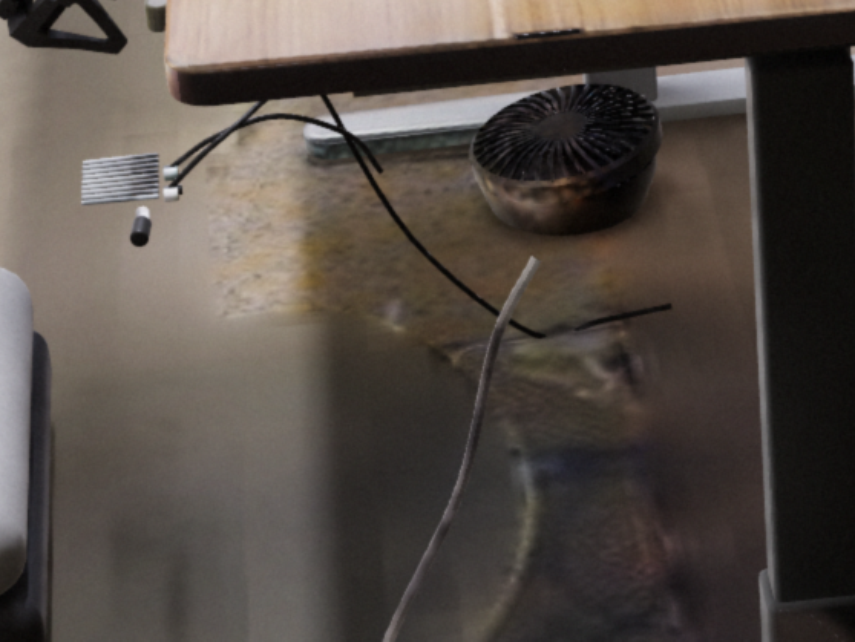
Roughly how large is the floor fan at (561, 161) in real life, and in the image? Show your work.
Actual span ≈ 20.0 cm
Edges: (476, 179), (661, 142)
Span in the image = √((661 − 476)² + (179 − 142)²) = 189 px
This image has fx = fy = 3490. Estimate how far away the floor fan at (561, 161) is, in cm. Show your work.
Depth = focal length × actual span ÷ span in the image = 3490 × 20.0 ÷ 189 = 369.3 cm
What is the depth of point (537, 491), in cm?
330.6
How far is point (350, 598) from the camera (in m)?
3.184
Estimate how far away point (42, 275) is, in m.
3.746
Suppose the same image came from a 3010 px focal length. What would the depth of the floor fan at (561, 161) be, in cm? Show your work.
Depth = focal length × actual span ÷ span in the image = 3010 × 20.0 ÷ 189 = 318.5 cm
